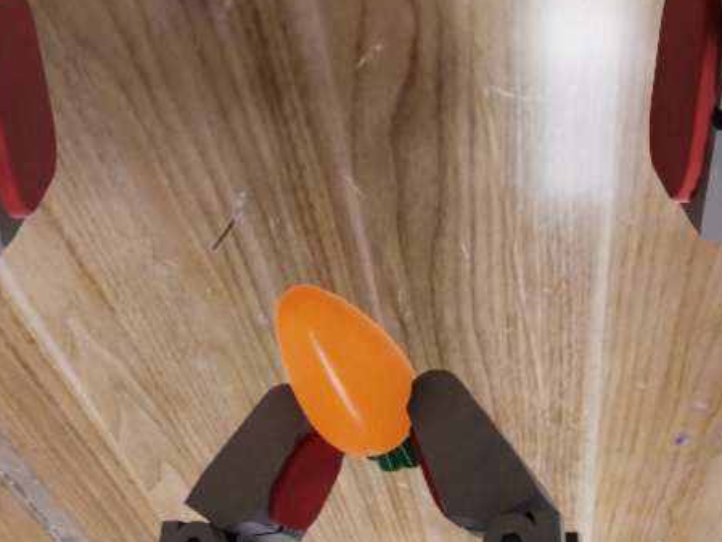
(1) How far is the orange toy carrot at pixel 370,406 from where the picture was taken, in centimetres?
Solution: About 24.6 centimetres
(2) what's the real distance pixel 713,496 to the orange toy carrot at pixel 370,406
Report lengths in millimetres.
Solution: About 342 millimetres
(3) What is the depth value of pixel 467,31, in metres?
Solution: About 0.298 metres
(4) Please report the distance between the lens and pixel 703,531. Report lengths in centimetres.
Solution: About 52.7 centimetres
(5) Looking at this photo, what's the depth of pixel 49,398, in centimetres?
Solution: About 47.8 centimetres
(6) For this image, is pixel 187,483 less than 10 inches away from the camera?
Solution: No
